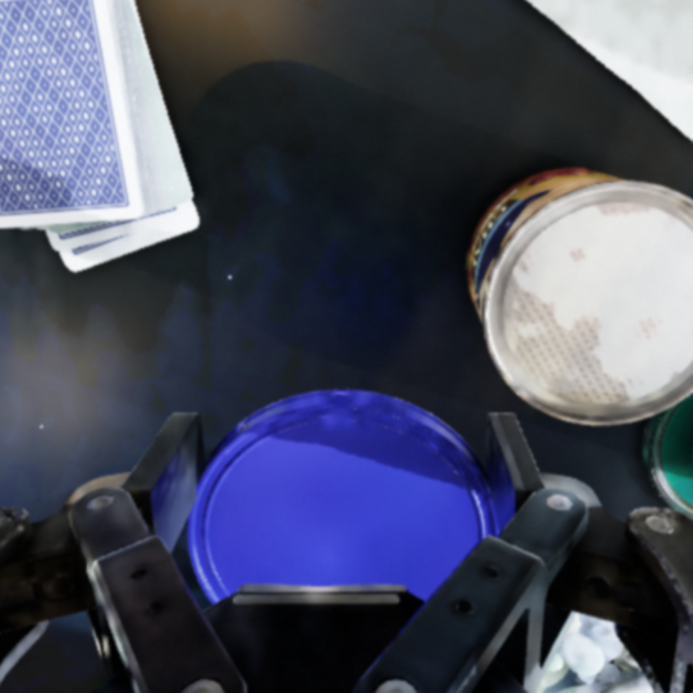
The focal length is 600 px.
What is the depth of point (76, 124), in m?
0.23
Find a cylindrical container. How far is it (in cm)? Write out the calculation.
Position in the image: (491, 271)
Edges: (571, 421), (628, 181)
Size in the image = sqrt((628 - 571)^2 + (421 - 181)^2) = 247 px
Real size: about 8.6 cm
Distance = focal length * real size / size in the image = 600 * 8.6 / 247 = 20.9 cm
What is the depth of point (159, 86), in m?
0.24
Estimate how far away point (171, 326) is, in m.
0.27
